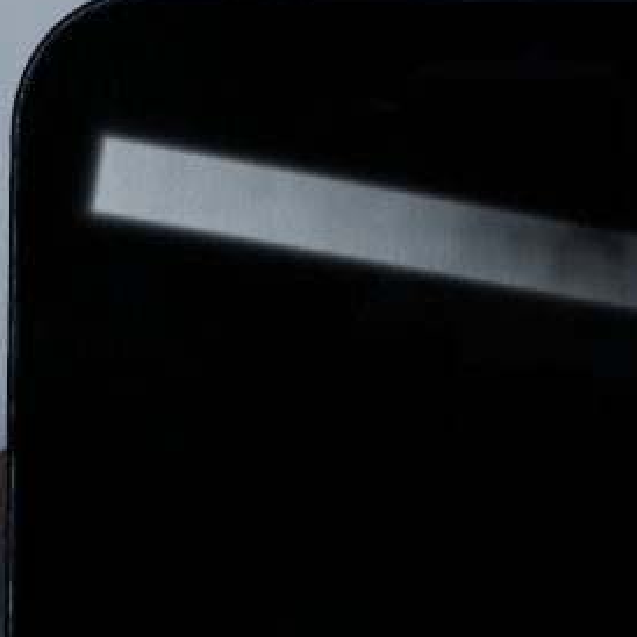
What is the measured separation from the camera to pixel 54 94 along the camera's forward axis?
0.381 ft

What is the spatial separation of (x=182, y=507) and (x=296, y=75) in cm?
3.8

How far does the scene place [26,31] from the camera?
0.277m

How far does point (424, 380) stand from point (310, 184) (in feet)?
0.063

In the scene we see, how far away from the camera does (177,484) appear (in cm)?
11.7

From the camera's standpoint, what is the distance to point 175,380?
0.382 feet

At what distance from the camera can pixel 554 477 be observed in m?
0.113

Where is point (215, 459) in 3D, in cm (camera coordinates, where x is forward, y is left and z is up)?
(11.7, 0.9, -1.2)

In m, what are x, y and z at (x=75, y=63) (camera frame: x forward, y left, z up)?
(0.116, 0.021, 0.022)

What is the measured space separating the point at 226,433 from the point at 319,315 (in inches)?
0.50

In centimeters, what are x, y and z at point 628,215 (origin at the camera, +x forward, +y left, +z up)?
(11.1, -2.6, 0.9)

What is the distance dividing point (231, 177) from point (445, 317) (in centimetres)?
2.2

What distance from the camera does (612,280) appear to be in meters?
0.111

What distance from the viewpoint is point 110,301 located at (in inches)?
4.60

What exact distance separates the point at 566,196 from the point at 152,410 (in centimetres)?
4.0

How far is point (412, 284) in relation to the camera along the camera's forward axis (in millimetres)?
113

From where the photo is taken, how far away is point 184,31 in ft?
0.375
